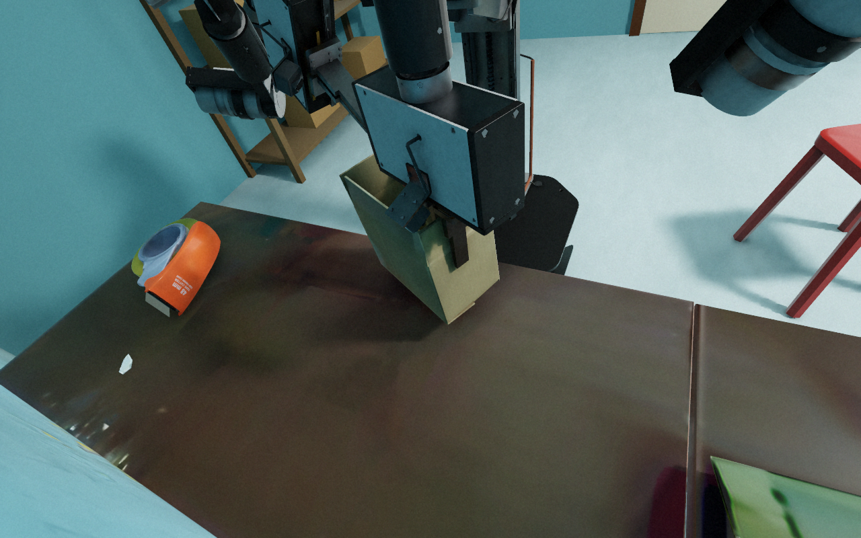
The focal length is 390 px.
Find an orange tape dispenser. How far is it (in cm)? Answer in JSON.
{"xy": [191, 251], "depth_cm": 59.9}
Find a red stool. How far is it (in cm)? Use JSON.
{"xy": [841, 144], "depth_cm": 103.0}
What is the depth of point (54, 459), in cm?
32.0
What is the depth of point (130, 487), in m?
0.38
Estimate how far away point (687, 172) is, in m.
1.73
